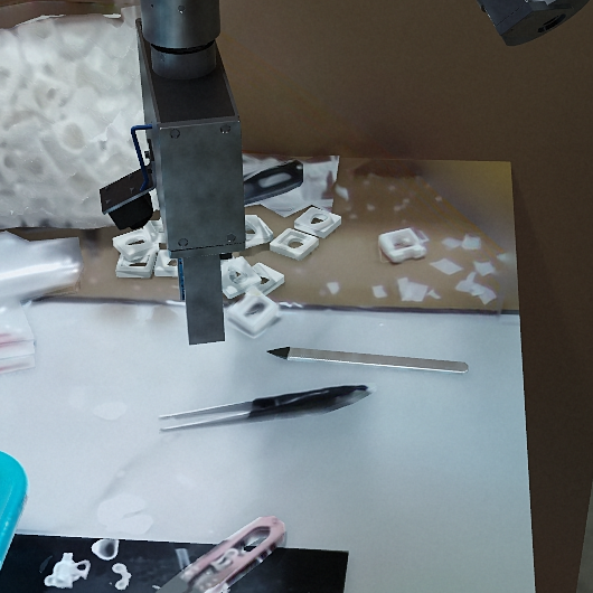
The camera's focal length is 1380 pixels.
At what distance from the camera does pixel (22, 270) appear? In millimetres, please. Number only.
1072
Guess how far pixel (161, 234) is from the lens. In millimetres, please. Number only.
1080
Is the distance from the camera to the tweezers seen at (310, 401) smaller than the distance from the camera to pixel (238, 244)? (yes/no)
no
Give me the depth of the black mat seen at (148, 571). In millimetres, please. Number only.
823
